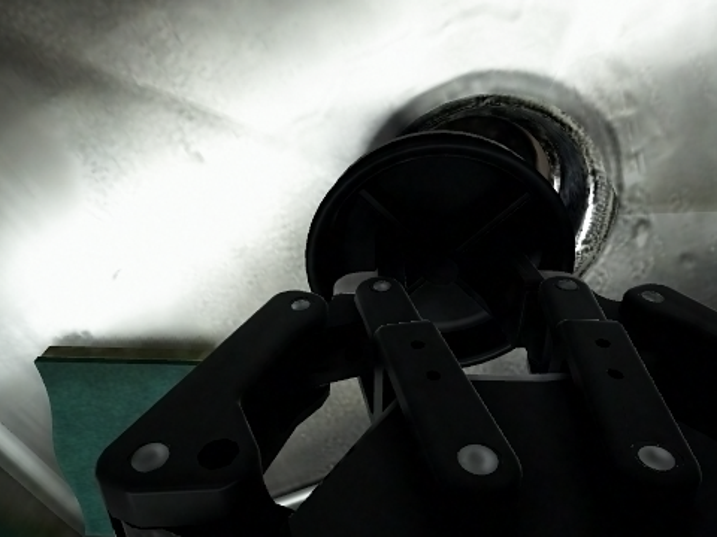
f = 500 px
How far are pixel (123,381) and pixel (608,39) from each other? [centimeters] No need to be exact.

about 23 cm

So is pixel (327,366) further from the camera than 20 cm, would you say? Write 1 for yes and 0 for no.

0

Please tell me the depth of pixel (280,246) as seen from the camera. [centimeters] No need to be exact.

about 21 cm

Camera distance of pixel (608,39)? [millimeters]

about 177 mm

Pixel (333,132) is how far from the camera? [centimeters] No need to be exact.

about 19 cm

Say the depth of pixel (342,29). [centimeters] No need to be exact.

about 17 cm

